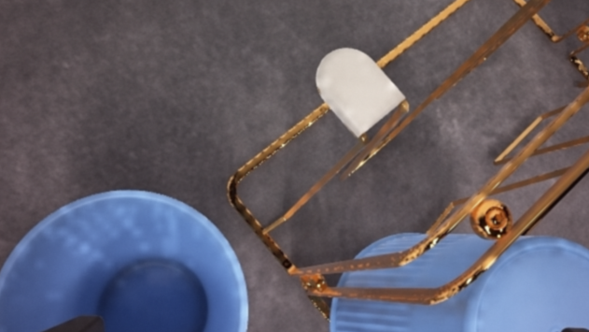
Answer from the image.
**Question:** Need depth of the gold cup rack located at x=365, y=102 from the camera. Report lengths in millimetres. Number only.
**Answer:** 174

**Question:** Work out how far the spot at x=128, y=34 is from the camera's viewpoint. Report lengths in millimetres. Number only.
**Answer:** 325

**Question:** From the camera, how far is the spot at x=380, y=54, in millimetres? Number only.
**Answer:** 345

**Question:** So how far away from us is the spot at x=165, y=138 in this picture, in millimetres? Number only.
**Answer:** 314

